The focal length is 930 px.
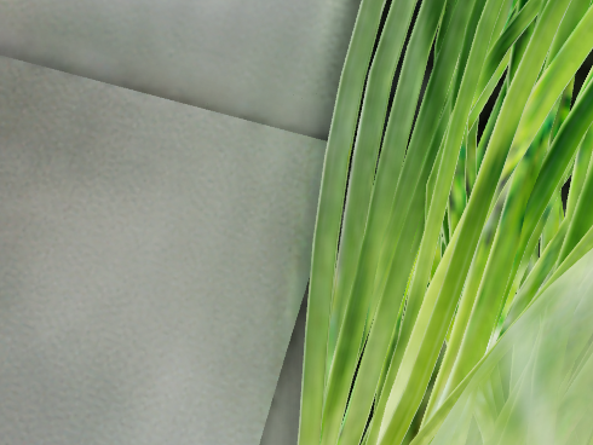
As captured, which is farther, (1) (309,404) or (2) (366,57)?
(2) (366,57)

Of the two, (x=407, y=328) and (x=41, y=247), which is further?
(x=41, y=247)

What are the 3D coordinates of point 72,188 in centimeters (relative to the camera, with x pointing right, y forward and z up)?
(-6.0, 24.6, 0.9)

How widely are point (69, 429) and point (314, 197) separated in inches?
3.48

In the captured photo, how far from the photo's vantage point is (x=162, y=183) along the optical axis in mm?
248

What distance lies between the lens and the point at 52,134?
248 mm

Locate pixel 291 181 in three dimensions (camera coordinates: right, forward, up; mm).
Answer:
(-2, 251, 11)

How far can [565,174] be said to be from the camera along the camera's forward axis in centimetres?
22.1

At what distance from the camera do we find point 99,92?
250 millimetres

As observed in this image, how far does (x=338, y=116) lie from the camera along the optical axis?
0.814 feet

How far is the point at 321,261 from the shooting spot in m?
0.239

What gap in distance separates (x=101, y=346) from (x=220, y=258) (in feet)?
0.128

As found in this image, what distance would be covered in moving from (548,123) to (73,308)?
12.7 centimetres

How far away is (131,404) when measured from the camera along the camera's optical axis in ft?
0.784

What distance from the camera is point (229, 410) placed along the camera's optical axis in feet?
0.791

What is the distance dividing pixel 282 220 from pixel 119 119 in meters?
0.052

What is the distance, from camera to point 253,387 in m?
0.242

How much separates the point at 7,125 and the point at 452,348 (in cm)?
13.1

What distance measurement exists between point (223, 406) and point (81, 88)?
0.307ft

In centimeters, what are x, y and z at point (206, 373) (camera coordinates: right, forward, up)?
(-2.4, 24.2, -3.9)
